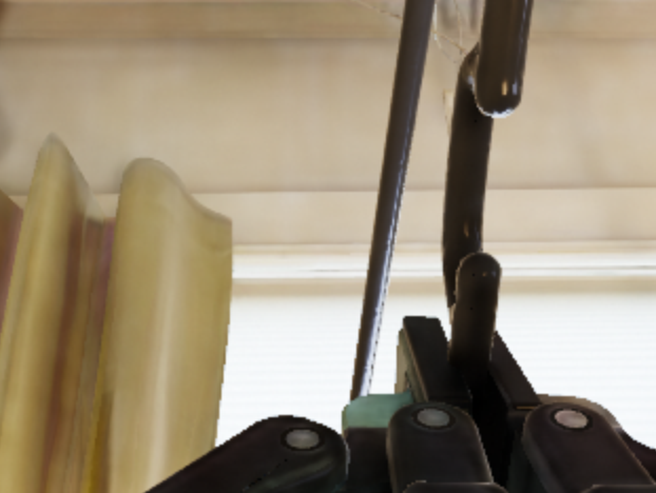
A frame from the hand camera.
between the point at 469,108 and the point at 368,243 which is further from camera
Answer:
point at 368,243
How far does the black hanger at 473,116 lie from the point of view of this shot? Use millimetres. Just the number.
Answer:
148
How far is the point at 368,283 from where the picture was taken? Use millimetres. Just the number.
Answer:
268
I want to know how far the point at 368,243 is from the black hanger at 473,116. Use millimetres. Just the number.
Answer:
1271
